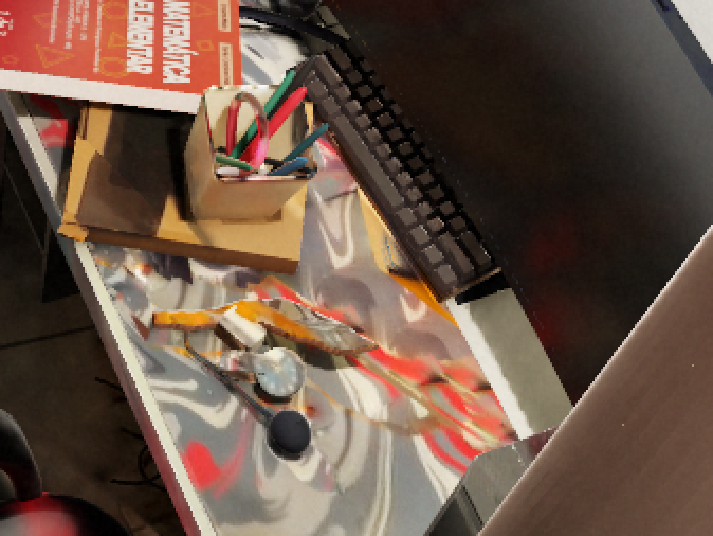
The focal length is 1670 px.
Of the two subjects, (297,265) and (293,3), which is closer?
(297,265)

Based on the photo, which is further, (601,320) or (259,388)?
(259,388)

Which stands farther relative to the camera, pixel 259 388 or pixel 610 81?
pixel 259 388

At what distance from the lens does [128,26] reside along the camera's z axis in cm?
160.5

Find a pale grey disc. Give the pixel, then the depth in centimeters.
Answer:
[280, 373], 147.4 centimeters

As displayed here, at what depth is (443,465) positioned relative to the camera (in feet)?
4.893

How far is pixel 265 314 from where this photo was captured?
1.491 m

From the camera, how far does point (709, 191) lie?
1174 mm

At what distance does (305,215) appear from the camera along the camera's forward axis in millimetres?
1594

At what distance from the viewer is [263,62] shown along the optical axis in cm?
167.7

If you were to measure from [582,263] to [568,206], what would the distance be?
4.7cm

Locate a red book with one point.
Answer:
[166, 60]

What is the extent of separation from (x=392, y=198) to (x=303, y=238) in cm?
9.3

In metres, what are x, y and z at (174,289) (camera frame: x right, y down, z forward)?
(-0.167, 0.020, 1.522)

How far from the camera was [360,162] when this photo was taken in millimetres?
1608

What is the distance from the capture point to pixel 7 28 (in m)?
1.561

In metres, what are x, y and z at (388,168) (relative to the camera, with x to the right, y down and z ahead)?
(0.030, -0.096, 1.606)

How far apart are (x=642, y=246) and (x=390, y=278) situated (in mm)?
361

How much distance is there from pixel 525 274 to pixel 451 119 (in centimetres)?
15.1
